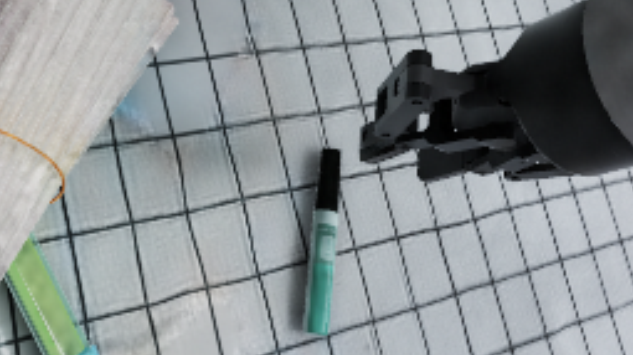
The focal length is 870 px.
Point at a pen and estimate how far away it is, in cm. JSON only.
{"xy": [316, 271], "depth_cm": 53.3}
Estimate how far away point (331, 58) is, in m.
0.61
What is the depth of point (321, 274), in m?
0.53
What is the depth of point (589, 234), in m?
0.68
